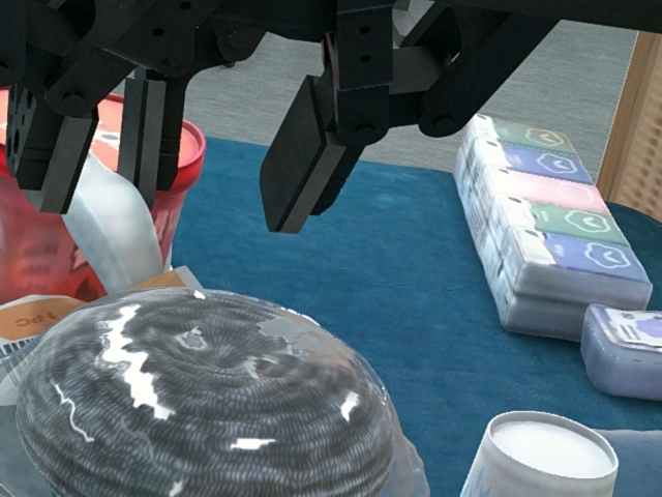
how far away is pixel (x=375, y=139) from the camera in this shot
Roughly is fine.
Approximately 40 cm.
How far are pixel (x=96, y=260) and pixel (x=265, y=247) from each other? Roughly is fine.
Approximately 60 cm.
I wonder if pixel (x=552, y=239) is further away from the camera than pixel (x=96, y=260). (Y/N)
Y.
